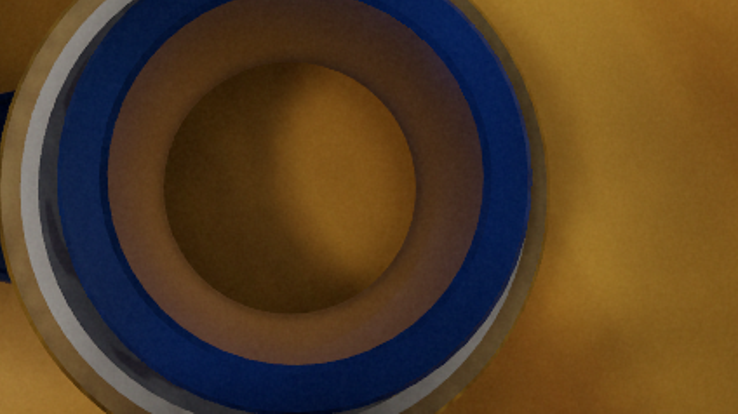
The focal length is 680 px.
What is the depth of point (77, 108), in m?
0.104
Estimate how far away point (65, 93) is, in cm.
11.1
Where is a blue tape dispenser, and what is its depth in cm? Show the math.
Pixel: (432, 53)
Edge pixels: (57, 178), (532, 178)
Apparent span = 532 - 57 = 475 px
Real span ≈ 7.3 cm
Depth = focal length * real span / apparent span = 680 * 7.3 / 475 = 10.5 cm
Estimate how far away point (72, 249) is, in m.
0.102
